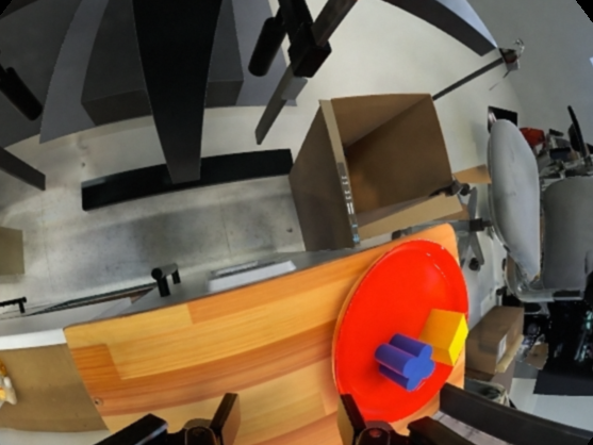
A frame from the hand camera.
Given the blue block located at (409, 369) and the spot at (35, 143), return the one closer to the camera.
The blue block located at (409, 369)
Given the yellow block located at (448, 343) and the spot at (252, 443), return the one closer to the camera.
The spot at (252, 443)
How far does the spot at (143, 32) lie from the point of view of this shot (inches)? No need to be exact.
~6 in
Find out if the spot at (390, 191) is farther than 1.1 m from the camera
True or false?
False
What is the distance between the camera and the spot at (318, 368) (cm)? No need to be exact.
~18 cm
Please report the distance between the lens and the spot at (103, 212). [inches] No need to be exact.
~23 in
